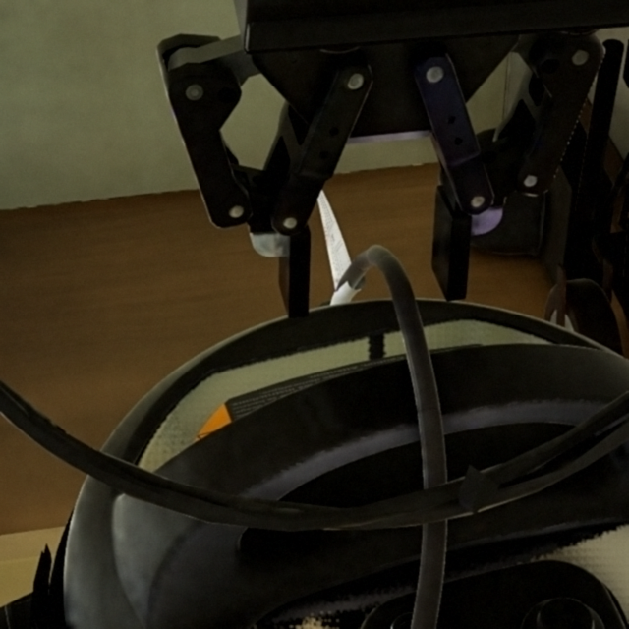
far object the spot at pixel <308, 1> vs the spot at pixel <614, 601>	the spot at pixel <614, 601>
far object the spot at pixel <0, 226> vs the dark cable seen at <427, 386>	the spot at pixel <0, 226>
far object the spot at pixel <487, 622> vs the spot at pixel <314, 279>	the spot at pixel <314, 279>
